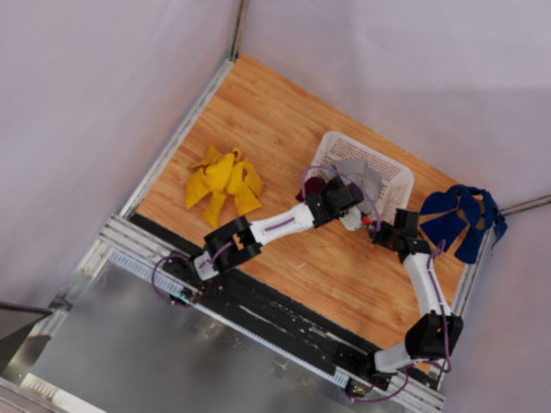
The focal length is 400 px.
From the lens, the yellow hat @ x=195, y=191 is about 1.24 m away.
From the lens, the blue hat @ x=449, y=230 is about 1.28 m away.
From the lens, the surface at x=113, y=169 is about 1.02 m away.
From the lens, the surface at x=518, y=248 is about 1.39 m away.
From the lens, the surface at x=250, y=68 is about 1.47 m away.
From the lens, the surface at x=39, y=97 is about 0.57 m away.
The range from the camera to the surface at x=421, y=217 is 1.46 m.
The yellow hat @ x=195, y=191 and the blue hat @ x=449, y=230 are 0.82 m apart.
